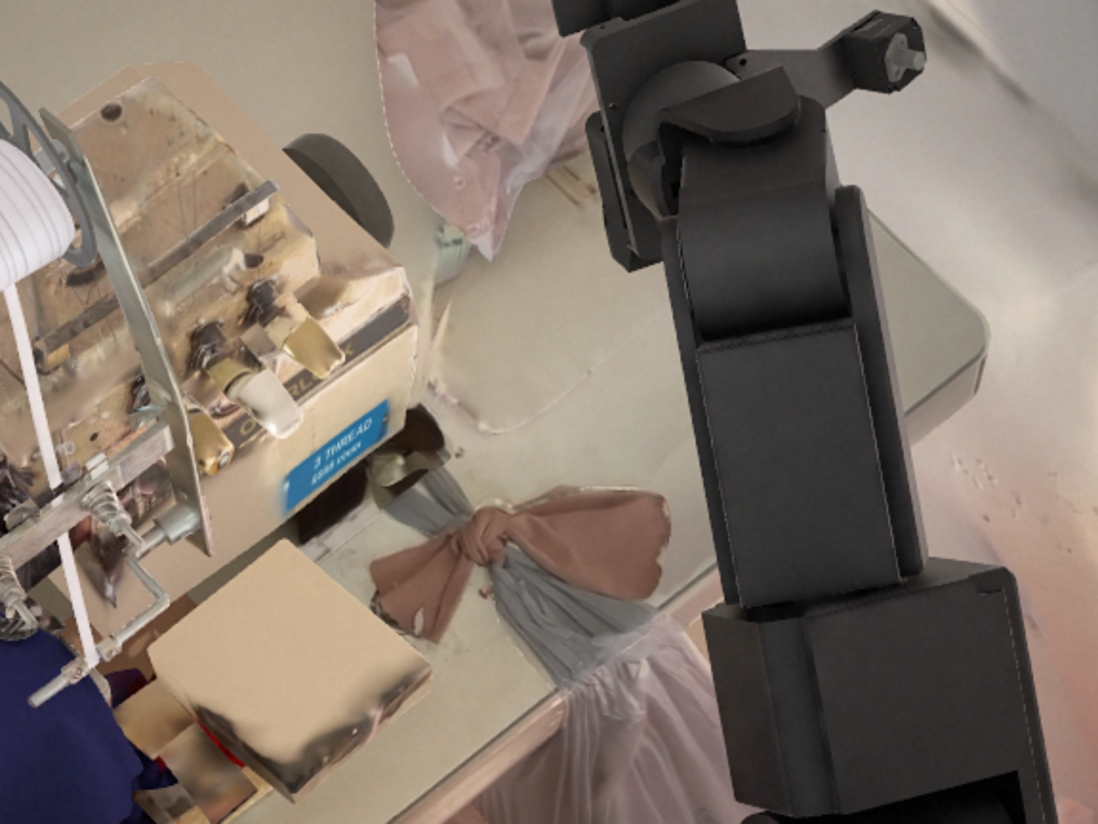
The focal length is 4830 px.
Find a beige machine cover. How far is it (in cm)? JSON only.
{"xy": [277, 636], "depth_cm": 199.4}
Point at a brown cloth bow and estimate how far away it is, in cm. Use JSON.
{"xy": [595, 540], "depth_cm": 205.2}
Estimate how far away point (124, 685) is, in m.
2.058
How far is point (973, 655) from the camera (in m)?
1.840
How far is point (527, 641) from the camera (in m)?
2.036
